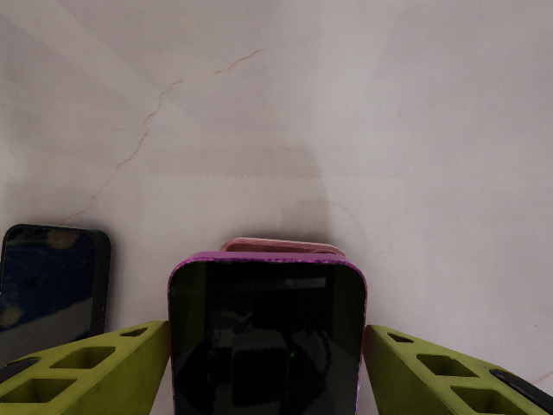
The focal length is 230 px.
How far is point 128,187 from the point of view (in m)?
0.157

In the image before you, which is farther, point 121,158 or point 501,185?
point 121,158

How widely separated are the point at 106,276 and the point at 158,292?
0.036m

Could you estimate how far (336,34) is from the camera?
14.4cm

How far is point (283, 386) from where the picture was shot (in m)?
0.086

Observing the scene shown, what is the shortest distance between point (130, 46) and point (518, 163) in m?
0.256

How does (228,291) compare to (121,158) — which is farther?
(121,158)

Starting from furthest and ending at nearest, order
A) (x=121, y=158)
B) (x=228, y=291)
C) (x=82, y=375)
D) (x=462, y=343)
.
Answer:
(x=121, y=158), (x=462, y=343), (x=228, y=291), (x=82, y=375)

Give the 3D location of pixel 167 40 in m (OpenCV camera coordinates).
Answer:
(-0.075, -0.115, 0.158)

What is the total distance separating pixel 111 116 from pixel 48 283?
0.118m

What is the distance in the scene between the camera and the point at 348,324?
0.083 m

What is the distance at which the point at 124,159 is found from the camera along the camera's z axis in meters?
0.158

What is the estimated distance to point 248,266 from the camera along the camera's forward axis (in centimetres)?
7.9

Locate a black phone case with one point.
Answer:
[103,277]

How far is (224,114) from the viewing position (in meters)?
0.151

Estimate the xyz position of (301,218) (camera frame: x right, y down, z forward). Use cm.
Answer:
(1.6, 0.7, 14.1)

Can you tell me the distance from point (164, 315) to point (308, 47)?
195mm

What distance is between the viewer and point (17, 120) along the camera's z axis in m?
0.170
